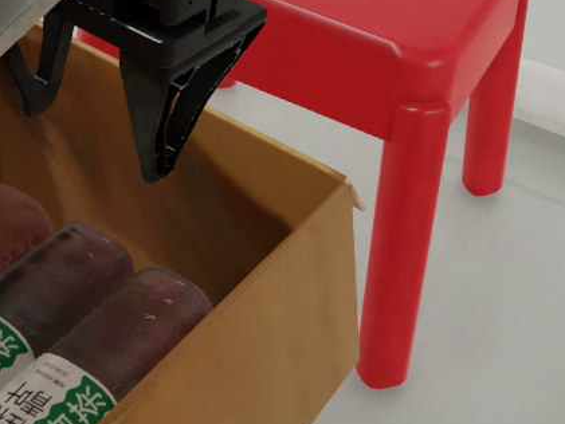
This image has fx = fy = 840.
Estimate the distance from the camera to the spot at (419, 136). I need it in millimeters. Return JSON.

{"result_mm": 571}

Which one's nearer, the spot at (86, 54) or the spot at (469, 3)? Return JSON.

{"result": "spot at (86, 54)"}

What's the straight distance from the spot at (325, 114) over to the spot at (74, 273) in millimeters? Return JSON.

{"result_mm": 211}

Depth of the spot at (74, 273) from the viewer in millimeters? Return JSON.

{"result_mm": 495}

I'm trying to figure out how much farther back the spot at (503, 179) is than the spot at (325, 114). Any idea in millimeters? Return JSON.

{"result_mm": 292}

